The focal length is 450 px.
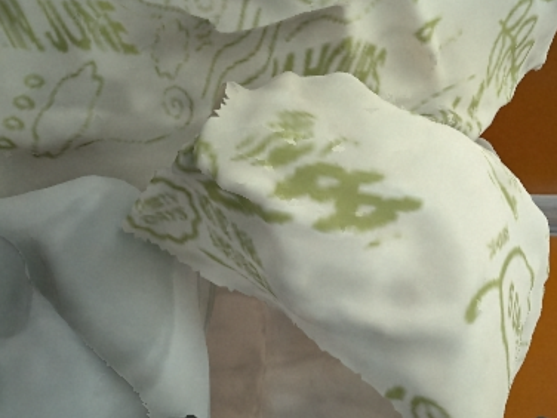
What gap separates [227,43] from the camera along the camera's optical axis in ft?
0.44

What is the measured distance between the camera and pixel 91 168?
0.489ft

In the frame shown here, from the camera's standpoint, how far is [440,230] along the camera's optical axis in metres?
0.08

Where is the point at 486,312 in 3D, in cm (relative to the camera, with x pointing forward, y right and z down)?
(7.8, 3.9, 1.9)

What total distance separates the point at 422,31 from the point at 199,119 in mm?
64

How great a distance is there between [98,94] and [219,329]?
7.67 inches

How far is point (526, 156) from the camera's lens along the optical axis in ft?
1.67

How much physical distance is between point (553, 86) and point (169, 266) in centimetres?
48.6

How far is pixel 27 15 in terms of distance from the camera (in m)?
0.14

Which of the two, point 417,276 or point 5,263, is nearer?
point 417,276

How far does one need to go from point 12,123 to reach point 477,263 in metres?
0.12

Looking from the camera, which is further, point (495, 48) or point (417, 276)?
point (495, 48)

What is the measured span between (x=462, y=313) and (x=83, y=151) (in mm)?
115

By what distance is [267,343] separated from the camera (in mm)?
173

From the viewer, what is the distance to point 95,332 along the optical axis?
0.10m

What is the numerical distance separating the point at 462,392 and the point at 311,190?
0.05 m

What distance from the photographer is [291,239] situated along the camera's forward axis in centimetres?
7.5

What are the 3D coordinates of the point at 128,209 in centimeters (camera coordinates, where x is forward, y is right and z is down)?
(11.6, -3.3, 0.1)

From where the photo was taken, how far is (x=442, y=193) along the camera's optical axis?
0.253 feet

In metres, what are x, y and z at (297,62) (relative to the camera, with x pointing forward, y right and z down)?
(0.120, 0.006, -0.037)
